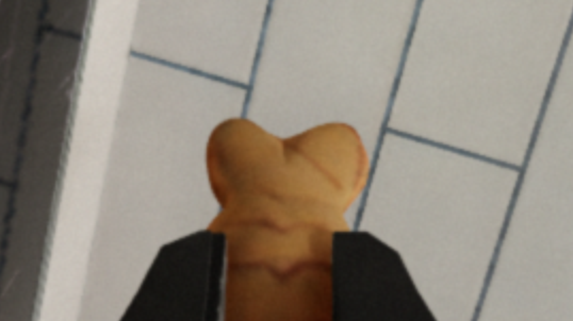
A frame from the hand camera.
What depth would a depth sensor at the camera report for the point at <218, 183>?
roughly 181 mm
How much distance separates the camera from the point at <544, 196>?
roughly 249 mm
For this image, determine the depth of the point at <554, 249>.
roughly 252 mm
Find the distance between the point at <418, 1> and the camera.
roughly 243 mm
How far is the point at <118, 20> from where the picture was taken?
roughly 250 mm
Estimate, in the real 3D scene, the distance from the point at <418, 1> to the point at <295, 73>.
roughly 38 mm
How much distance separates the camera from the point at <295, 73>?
roughly 256 mm
